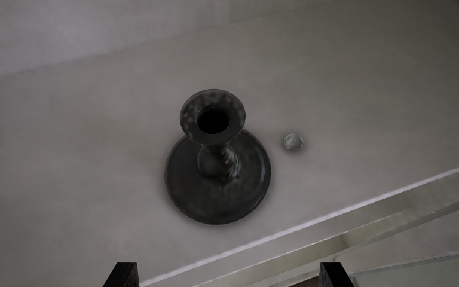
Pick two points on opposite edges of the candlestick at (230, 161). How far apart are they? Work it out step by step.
True size ~ 9.3 cm
Edges: (174, 145), (271, 173)
Size in the image = sqrt((271 - 174)**2 + (173 - 145)**2) = 101 px
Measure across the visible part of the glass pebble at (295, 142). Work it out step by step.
True size ~ 1.7 cm
Edges: (284, 142), (303, 142)
Size in the image = 303 - 284 = 19 px
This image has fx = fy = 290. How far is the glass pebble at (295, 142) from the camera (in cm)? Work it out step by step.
Distance from the camera = focal length * true size / size in the image = 290 * 1.7 / 19 = 25.9 cm
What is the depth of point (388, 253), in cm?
55.7
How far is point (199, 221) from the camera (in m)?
0.237
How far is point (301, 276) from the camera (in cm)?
92.0
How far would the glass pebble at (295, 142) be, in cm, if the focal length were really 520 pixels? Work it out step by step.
Distance from the camera = focal length * true size / size in the image = 520 * 1.7 / 19 = 46.5 cm
